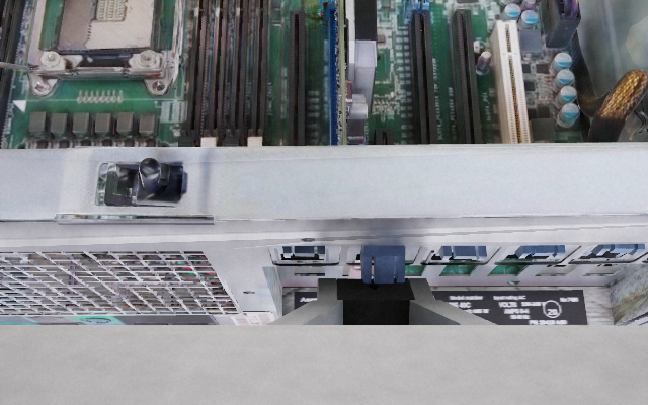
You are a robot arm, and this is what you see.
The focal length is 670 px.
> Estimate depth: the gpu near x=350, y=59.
roughly 25.5 cm
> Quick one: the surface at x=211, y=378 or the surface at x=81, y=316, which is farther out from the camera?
the surface at x=81, y=316
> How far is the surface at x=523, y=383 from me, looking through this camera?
roughly 10.7 cm
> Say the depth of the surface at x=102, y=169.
roughly 30.4 cm
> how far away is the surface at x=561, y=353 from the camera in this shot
roughly 11.6 cm
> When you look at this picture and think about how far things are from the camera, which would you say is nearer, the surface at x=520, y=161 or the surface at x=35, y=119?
the surface at x=520, y=161
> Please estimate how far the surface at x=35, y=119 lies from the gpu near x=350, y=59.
roughly 15.7 cm
